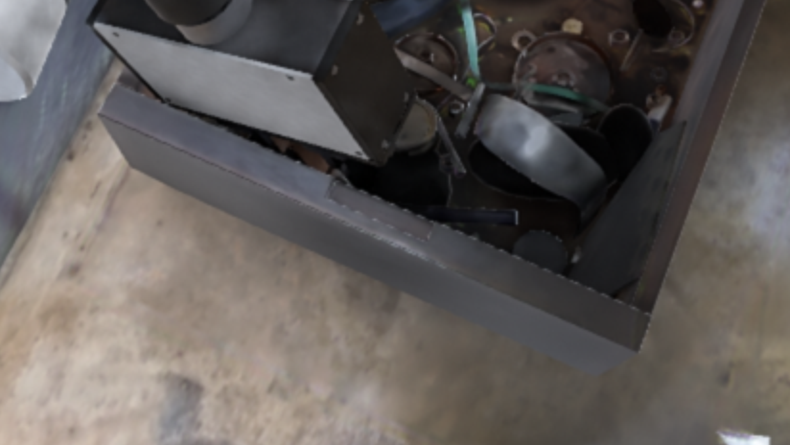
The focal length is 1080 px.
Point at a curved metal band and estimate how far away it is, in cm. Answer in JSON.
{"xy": [511, 139], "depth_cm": 60.9}
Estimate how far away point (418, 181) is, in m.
0.627
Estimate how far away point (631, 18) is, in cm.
67.5
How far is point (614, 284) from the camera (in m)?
0.550
